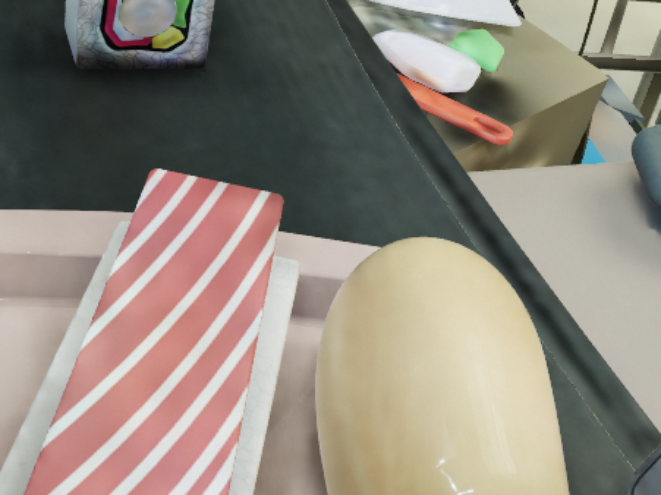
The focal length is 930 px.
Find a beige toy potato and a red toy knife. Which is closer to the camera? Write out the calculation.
Beige toy potato: at (409, 425), depth ≈ 13.7 cm
Red toy knife: at (465, 120), depth ≈ 74.7 cm
Comparison: 13.7 < 74.7
Closer to the camera: beige toy potato
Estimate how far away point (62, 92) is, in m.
0.250
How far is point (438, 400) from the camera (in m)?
0.139
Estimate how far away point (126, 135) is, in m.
0.241
